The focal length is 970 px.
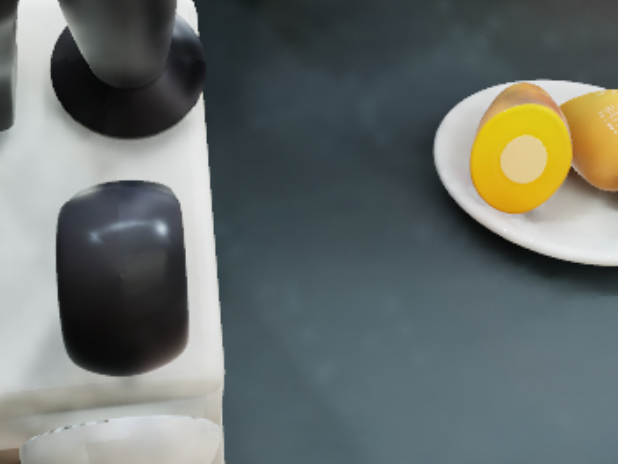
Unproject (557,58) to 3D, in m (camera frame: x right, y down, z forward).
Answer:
(0.106, -0.074, 0.404)

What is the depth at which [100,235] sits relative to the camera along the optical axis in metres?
0.090

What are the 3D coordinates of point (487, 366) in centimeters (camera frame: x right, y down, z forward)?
(5.1, 3.8, 28.0)

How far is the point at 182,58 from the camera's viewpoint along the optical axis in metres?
0.149

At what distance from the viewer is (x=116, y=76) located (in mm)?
139

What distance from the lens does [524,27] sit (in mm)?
422

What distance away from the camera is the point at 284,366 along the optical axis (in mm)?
278

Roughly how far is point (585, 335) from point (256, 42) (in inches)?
7.43

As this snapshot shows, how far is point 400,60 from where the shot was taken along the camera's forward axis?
39.7 cm

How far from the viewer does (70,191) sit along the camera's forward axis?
0.147 metres

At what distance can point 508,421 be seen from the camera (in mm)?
266

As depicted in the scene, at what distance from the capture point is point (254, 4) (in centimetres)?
42.6

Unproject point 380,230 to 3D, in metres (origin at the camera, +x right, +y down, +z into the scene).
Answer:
(0.024, -0.001, 0.320)
